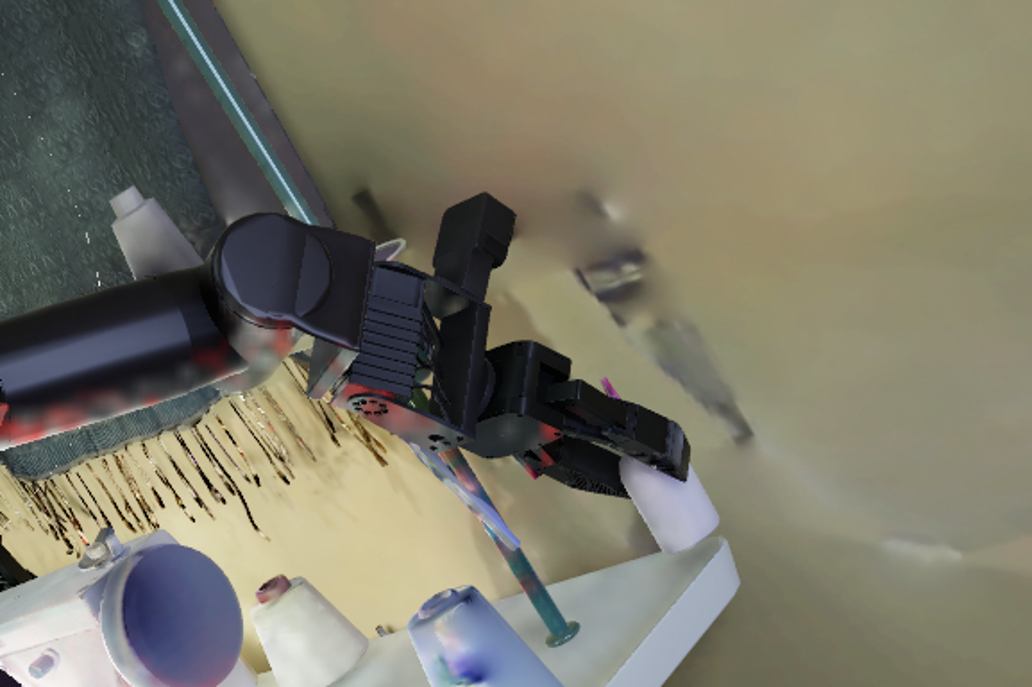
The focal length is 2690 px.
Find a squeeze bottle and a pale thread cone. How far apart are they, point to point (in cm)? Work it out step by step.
Squeeze bottle: at (668, 503), depth: about 185.7 cm
Pale thread cone: at (152, 254), depth: about 193.6 cm
Difference in the image plane: about 40.9 cm
Depth difference = 193.6 - 185.7 = 7.9 cm
Total distance = sqrt(difference in the image plane^2 + depth difference^2) = sqrt(40.9^2 + 7.9^2) = 41.7 cm
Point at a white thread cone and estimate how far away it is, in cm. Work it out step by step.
Location: (296, 630)
Edge pixels: (278, 574), (332, 682)
Apparent span = sqrt((332 - 278)^2 + (682 - 574)^2) = 121 px
Real span: about 9.7 cm
Distance from the camera = focal length * real span / apparent span = 2690 * 9.7 / 121 = 215.6 cm
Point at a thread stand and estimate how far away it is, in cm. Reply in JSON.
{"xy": [465, 489], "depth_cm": 185.2}
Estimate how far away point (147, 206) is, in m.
1.938
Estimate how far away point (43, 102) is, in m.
2.013
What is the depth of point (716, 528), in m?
1.875
